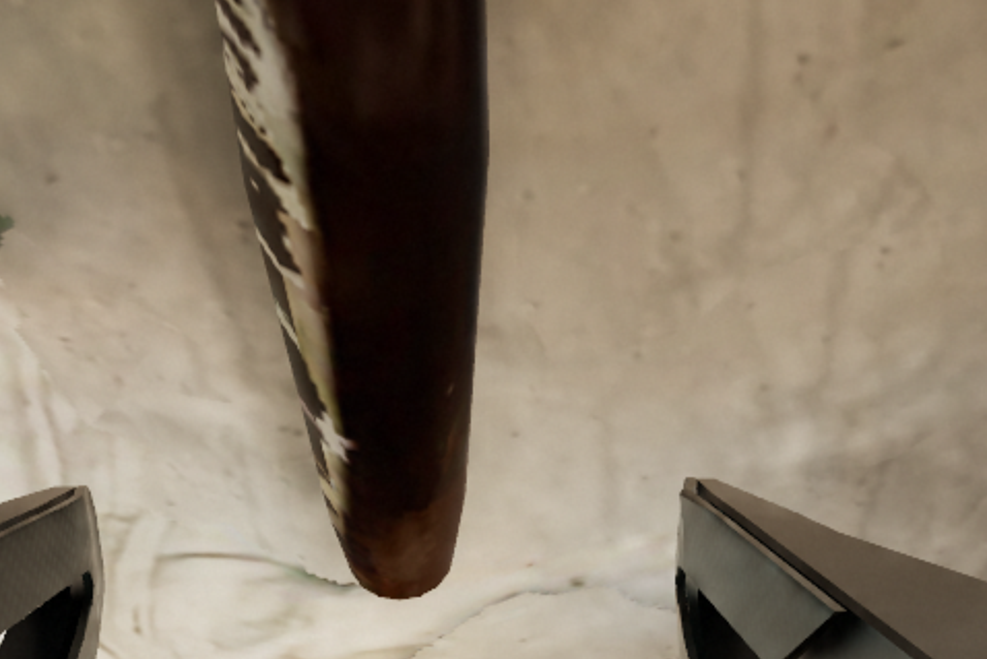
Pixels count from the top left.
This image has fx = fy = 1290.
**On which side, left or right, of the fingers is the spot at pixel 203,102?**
left

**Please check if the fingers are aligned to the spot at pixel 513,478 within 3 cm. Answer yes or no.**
no

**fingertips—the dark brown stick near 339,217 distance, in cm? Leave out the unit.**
6.1

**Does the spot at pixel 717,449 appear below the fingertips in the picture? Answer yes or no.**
no

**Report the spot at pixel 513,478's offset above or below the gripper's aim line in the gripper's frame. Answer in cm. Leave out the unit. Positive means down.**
+6.2

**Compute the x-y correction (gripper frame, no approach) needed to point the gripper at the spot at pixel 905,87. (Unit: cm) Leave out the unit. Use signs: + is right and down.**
+8.2, -3.4

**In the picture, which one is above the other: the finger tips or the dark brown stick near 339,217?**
the dark brown stick near 339,217

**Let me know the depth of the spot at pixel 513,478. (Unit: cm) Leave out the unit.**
29.4

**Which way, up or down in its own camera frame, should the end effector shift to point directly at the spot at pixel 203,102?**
up

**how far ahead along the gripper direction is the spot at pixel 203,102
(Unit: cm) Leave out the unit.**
8.7

